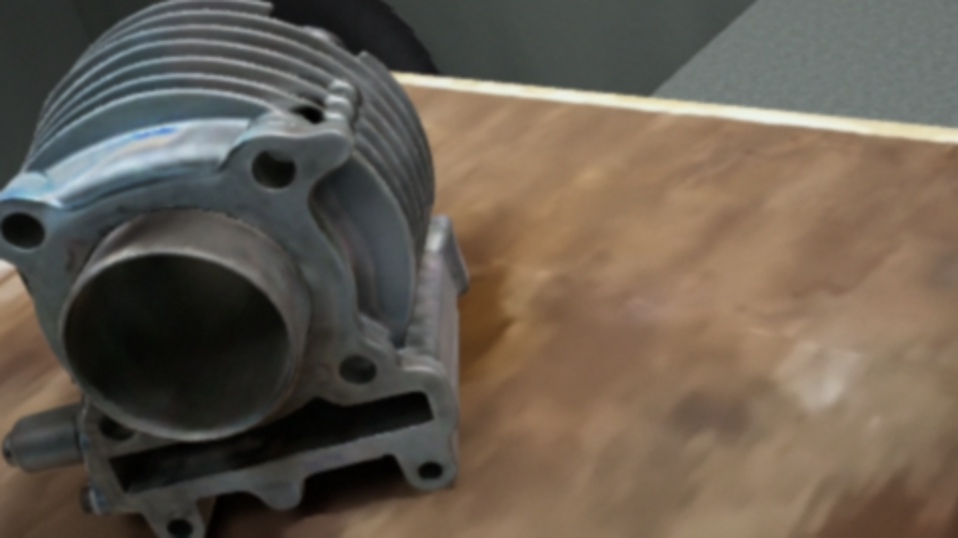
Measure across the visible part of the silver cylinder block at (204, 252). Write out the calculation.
Physical size ≈ 14.3 cm
Endpoints: (139, 12), (275, 509)
Size in the image = sqrt((275 - 139)^2 + (509 - 12)^2) = 515 px
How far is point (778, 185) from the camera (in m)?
0.410
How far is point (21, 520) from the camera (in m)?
0.357
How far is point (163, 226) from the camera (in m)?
0.271
